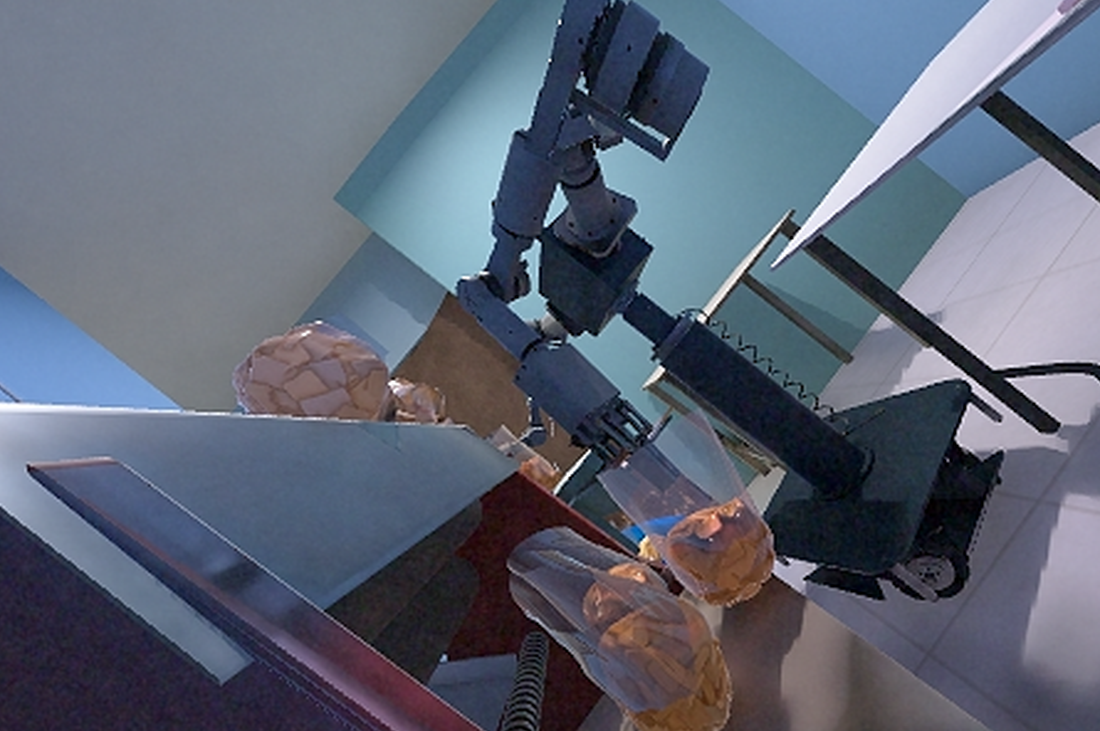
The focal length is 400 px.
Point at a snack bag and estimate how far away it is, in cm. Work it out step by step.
Position in the image: (688, 487)
Opposite edges: (650, 444), (751, 596)
Apparent span = √((751 - 650)² + (596 - 444)²) = 182 px
Real span ≈ 19.1 cm
Distance from the camera = focal length · real span / apparent span = 400 · 19.1 / 182 = 42.0 cm
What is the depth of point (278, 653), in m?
0.11
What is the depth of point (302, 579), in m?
0.14
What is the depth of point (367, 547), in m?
0.18
